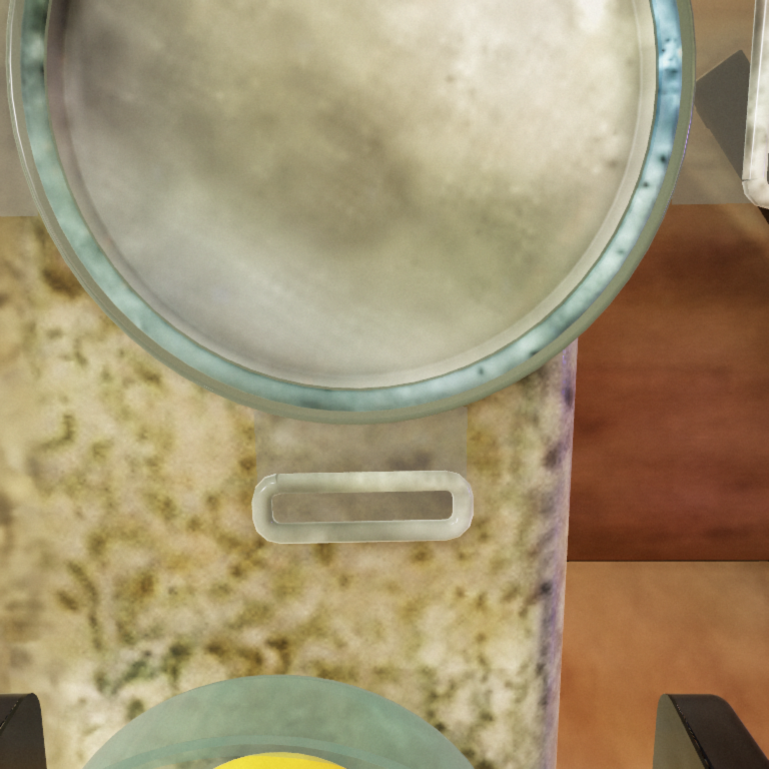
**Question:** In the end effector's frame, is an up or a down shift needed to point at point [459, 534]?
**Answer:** down

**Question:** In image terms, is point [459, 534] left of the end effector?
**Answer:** Nope.

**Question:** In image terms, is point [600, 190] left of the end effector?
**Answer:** Nope.

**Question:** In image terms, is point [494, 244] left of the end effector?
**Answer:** Nope.

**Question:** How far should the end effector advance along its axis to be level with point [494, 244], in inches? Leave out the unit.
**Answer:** 3.6

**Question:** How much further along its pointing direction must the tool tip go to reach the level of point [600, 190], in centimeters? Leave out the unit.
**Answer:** 9.1

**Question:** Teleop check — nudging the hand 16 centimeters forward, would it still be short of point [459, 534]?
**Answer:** Nope.

